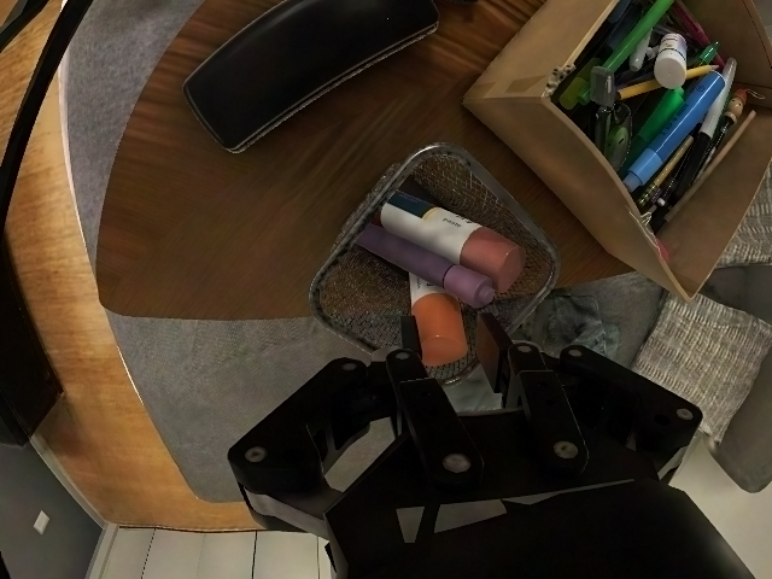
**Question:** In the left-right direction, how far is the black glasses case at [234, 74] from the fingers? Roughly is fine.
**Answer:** The TCP must translate sideways to align with the black glasses case, by 11 cm to the left.

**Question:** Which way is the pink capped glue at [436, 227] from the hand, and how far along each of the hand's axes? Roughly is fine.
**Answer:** The displacement from the fingertips to the pink capped glue at [436, 227] in the end-effector frame is 0 cm to the left, 4 cm up and 4 cm forward.

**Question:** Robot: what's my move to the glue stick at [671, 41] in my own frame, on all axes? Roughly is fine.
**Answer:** To bring the fingertips to the glue stick at [671, 41], the gripper must move 17 cm to the right, 19 cm up and 5 cm forward.

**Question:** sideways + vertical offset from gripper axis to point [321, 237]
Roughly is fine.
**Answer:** Relative to where the gripper currently aims, point [321, 237] lies 7 cm to the left and 3 cm up.

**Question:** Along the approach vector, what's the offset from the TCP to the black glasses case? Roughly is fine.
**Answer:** The fingertips would come level with the black glasses case after a forward move of 4 cm.

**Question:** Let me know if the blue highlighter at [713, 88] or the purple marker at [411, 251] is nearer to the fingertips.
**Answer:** Relative to the fingertips, the closer of the blue highlighter at [713, 88] and the purple marker at [411, 251] is the purple marker.

